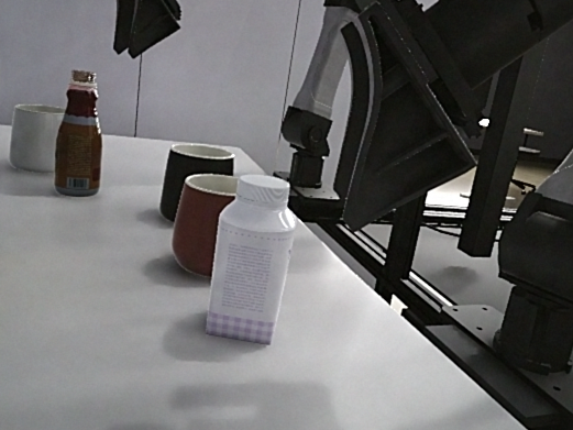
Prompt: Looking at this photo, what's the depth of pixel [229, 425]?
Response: Estimated at 32.4 cm.

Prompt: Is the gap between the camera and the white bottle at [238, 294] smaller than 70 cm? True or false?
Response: true

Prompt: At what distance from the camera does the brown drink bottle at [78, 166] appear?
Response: Around 70.1 cm.

